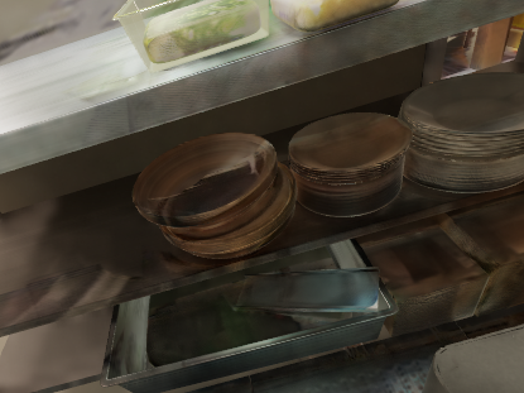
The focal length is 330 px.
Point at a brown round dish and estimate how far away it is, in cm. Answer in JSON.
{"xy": [190, 177], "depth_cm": 69.5}
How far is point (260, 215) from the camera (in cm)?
55.6
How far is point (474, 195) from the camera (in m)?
0.628
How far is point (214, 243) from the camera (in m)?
0.547
